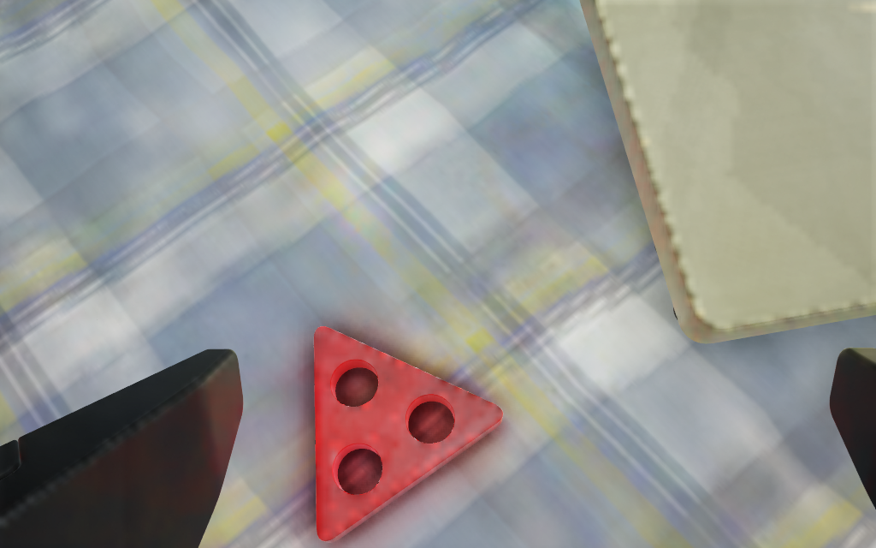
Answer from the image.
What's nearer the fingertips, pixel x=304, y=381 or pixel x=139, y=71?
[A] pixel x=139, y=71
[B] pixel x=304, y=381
B
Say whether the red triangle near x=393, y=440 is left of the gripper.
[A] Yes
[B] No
A
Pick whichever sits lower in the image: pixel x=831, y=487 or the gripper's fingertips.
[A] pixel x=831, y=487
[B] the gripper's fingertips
A
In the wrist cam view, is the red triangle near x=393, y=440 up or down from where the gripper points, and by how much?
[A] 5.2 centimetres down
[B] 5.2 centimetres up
A
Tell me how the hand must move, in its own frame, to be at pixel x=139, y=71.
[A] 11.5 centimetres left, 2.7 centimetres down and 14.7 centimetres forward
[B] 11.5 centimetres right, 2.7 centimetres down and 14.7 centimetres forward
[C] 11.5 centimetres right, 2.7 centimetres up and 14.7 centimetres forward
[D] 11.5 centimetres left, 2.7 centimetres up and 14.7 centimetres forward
D
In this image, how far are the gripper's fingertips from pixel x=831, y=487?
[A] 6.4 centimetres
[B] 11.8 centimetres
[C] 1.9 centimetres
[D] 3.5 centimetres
B
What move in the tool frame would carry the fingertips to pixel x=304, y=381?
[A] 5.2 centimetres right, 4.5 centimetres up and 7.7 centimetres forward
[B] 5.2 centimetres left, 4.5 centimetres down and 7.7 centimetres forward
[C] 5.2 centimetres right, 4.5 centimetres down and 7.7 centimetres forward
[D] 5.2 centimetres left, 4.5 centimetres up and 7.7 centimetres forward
B
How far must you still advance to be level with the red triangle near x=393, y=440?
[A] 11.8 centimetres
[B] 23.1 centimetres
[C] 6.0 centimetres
C
